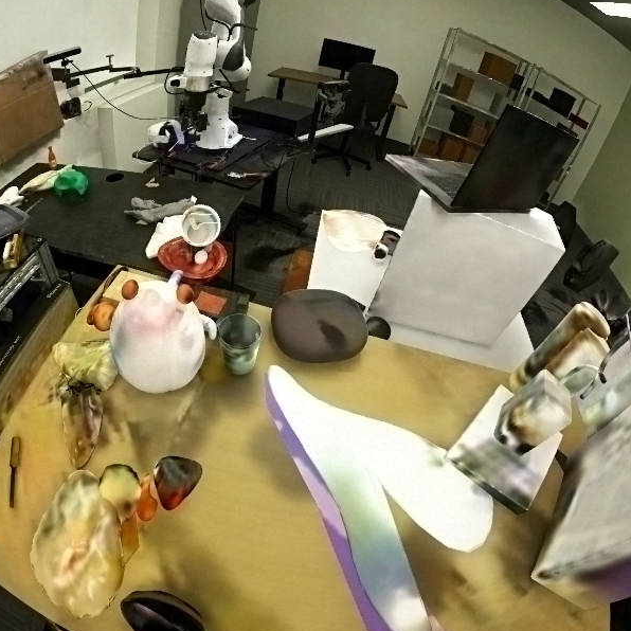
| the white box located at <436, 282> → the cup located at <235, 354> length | 55 cm. |
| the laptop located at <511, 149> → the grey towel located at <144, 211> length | 98 cm. |
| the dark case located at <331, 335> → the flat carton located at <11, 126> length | 180 cm. |
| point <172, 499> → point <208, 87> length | 103 cm. |
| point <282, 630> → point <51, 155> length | 166 cm. |
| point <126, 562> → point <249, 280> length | 166 cm. |
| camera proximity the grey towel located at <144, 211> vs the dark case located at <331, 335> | The dark case. |
